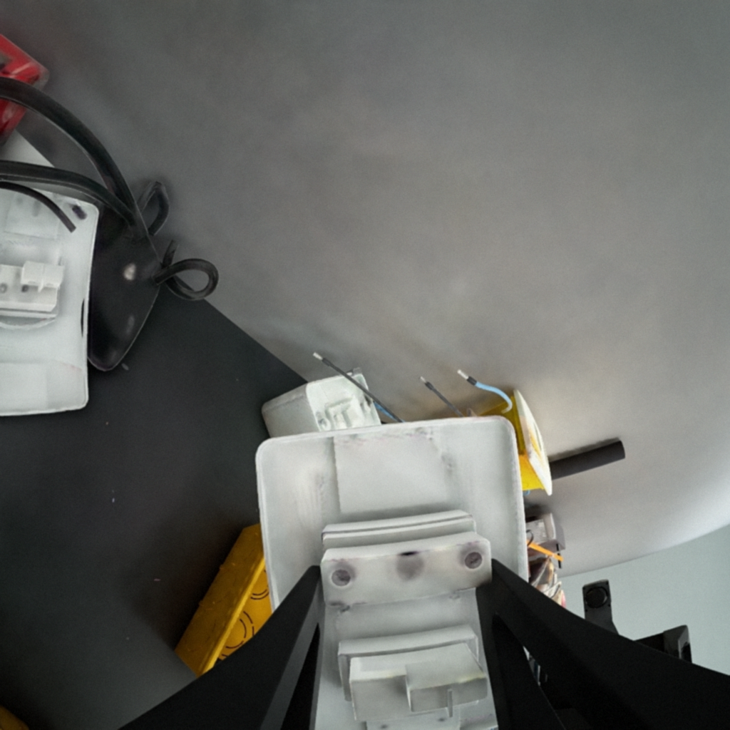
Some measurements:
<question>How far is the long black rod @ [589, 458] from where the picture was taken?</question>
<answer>Depth: 418 millimetres.</answer>
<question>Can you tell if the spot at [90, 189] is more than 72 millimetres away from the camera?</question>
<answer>Yes</answer>
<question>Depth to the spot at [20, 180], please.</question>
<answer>Roughly 88 millimetres.</answer>
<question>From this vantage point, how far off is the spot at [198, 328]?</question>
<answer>Estimated at 238 millimetres.</answer>
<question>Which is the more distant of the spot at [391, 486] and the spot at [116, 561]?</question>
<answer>It's the spot at [116, 561].</answer>
